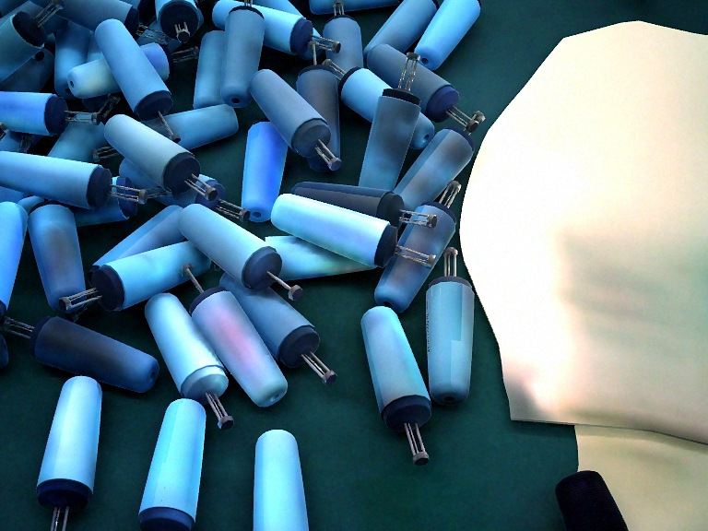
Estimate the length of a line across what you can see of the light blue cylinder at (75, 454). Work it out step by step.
Actual span ≈ 3.4 cm
Edges: (46, 448), (96, 459)
Span in the image = sqrt((96 - 46)^2 + (459 - 448)^2) = 51 px
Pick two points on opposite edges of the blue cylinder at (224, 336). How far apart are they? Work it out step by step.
Actual span ≈ 3.3 cm
Edges: (211, 347), (249, 319)
Span in the image = sqrt((249 - 211)^2 + (347 - 319)^2) = 47 px
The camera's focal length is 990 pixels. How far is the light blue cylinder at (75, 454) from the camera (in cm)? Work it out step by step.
Depth = focal length * actual span / span in the image = 990 * 3.4 / 51 = 66.0 cm
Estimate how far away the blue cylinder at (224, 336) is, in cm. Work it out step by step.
Depth = focal length * actual span / span in the image = 990 * 3.3 / 47 = 69.5 cm
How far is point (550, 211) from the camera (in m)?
0.796
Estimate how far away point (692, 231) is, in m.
0.774
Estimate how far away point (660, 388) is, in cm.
68.8
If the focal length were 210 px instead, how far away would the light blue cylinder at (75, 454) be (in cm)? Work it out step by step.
Depth = focal length * actual span / span in the image = 210 * 3.4 / 51 = 14.0 cm
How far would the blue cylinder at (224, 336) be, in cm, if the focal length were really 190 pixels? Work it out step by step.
Depth = focal length * actual span / span in the image = 190 * 3.3 / 47 = 13.3 cm
